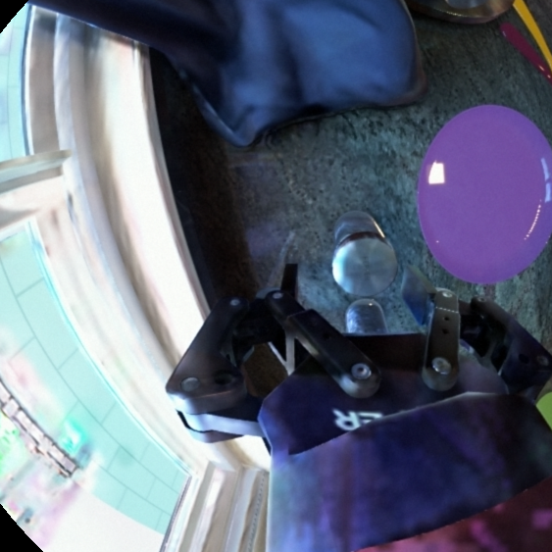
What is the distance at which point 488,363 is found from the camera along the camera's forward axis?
0.091 meters

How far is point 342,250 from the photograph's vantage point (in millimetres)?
167

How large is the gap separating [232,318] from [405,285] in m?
0.106

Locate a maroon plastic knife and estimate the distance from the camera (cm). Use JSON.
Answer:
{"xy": [533, 63], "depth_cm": 11.7}

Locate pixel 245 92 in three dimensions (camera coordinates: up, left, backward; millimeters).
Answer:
(153, 30, -189)

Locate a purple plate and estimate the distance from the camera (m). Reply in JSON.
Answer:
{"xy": [495, 209], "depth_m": 0.205}

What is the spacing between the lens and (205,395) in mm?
70

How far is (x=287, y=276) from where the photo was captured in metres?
0.144

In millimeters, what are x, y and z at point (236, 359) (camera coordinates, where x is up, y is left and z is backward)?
(-37, 18, -114)

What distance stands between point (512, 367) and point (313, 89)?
0.235 metres

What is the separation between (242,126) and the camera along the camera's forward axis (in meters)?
0.200

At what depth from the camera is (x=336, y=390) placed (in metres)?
0.071

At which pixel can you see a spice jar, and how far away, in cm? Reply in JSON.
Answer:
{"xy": [457, 2], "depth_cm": 9.1}

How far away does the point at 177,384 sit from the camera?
7.3cm

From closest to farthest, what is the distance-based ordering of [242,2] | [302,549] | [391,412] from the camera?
[302,549]
[391,412]
[242,2]

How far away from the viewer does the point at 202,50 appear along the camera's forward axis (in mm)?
164

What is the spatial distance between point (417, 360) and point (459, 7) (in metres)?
0.262

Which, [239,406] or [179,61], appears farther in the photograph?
[179,61]

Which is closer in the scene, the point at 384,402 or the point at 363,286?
the point at 384,402

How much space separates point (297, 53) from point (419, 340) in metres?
0.224
